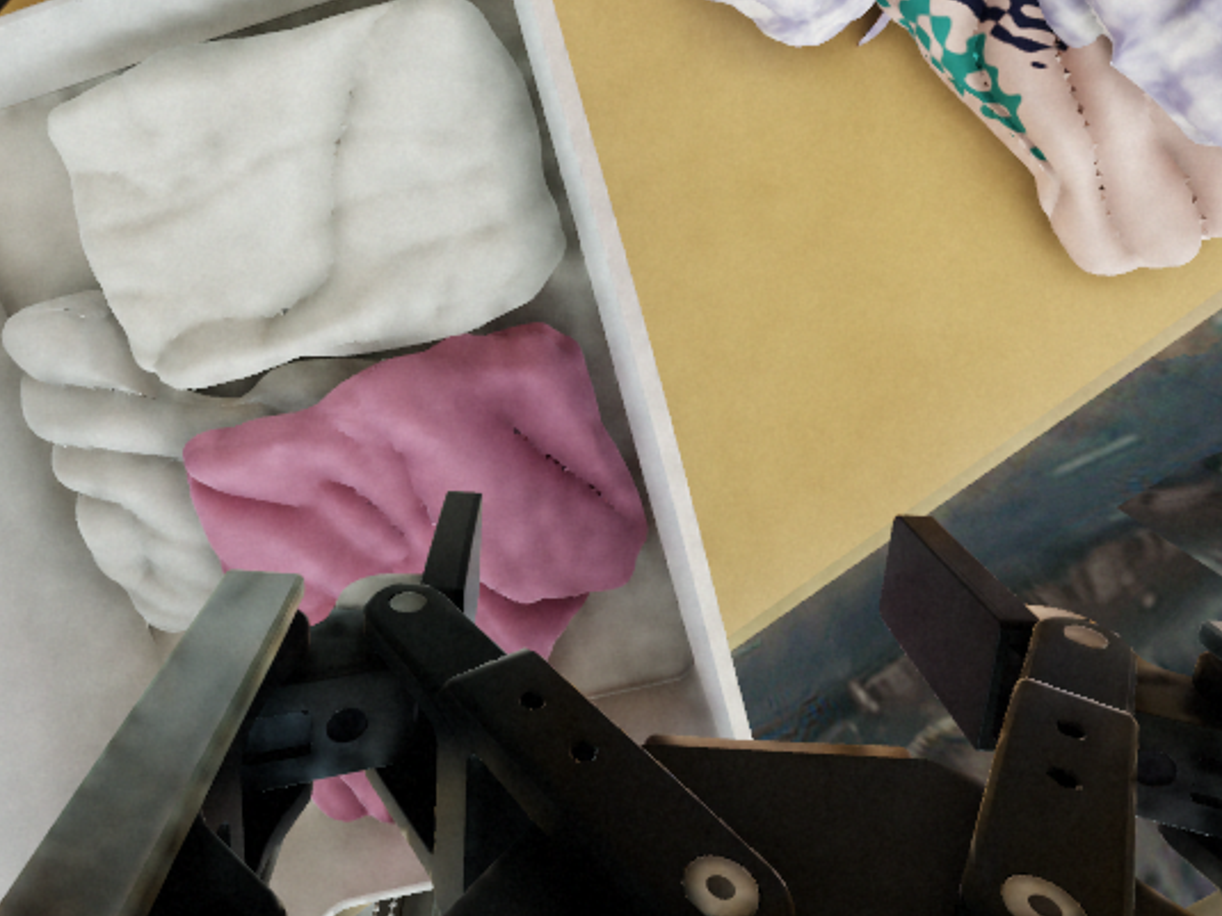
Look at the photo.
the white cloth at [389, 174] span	0.178 m
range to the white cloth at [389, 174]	0.301 m
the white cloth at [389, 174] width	0.125 m
